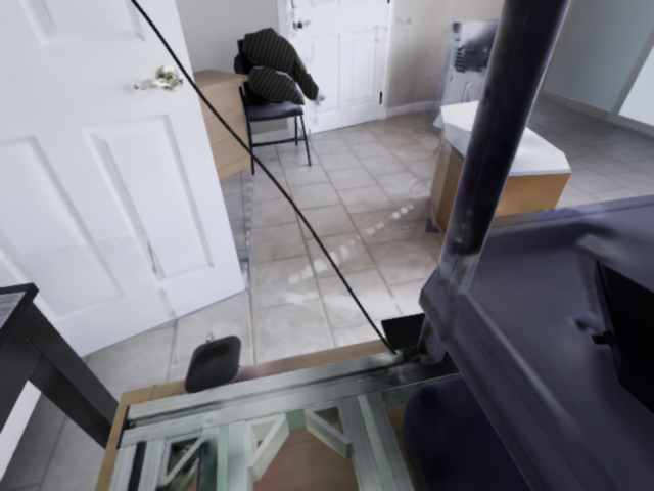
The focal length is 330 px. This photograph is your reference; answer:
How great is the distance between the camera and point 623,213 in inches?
14.22

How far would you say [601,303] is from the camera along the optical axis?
256 mm

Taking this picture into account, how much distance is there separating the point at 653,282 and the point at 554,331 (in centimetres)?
12.0

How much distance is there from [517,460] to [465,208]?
15.6 centimetres

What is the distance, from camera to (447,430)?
0.258 m

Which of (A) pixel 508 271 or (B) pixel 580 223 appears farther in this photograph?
(B) pixel 580 223

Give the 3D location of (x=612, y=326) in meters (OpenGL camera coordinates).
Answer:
(0.196, -0.056, -0.224)

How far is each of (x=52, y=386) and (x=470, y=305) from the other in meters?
0.681

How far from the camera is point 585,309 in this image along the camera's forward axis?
0.856 feet

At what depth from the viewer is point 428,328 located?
319 mm

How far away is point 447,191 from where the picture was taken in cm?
156.8

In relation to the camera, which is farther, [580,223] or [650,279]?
[580,223]

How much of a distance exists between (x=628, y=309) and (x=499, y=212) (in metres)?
1.187

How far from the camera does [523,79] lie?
169 millimetres

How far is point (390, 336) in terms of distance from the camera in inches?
16.22

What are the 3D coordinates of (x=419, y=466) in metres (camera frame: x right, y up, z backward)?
(0.074, -0.178, -0.264)

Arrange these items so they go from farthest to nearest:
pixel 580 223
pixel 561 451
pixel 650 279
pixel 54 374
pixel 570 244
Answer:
pixel 54 374, pixel 580 223, pixel 570 244, pixel 650 279, pixel 561 451

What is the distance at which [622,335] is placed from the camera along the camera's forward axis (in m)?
0.215

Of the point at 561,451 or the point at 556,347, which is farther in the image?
the point at 556,347

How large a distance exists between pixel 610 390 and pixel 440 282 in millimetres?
125

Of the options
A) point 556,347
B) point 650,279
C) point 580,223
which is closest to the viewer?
point 556,347

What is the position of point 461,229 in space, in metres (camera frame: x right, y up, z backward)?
(0.097, 0.011, -0.236)

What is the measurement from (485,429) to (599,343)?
0.343 feet
